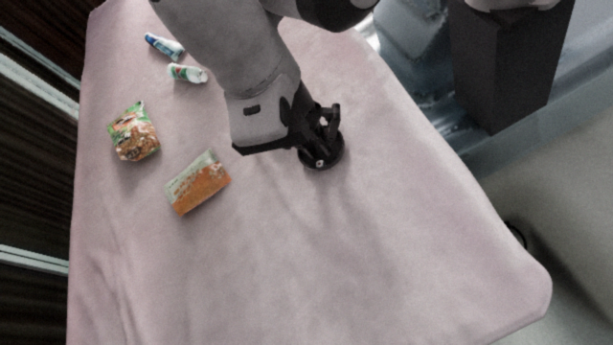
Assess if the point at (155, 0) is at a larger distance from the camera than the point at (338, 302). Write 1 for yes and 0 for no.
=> 0
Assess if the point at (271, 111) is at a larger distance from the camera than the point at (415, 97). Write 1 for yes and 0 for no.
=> 0
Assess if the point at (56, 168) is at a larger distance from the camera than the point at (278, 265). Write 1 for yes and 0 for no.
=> 1
